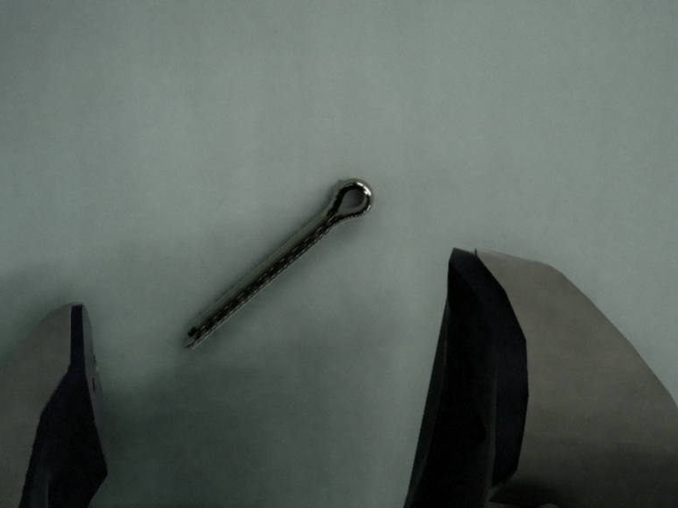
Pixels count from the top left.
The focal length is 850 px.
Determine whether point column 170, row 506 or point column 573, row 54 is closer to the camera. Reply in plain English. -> point column 573, row 54
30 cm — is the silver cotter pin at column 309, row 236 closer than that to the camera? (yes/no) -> Yes.
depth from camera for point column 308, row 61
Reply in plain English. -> I'd estimate 12.9 cm.
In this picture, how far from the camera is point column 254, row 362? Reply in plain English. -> Maybe 14.4 cm.
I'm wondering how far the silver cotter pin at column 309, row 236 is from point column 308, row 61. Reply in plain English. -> About 2.7 cm.
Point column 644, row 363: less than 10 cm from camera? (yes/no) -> Yes.
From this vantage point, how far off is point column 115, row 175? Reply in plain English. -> 13.3 cm.
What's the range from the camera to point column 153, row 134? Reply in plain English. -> Point column 153, row 134 sits about 13.1 cm away.
